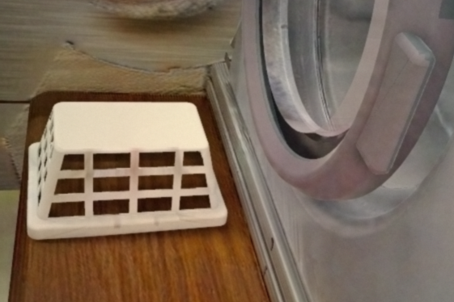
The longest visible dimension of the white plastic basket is 144 mm.
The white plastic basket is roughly 101 mm across.
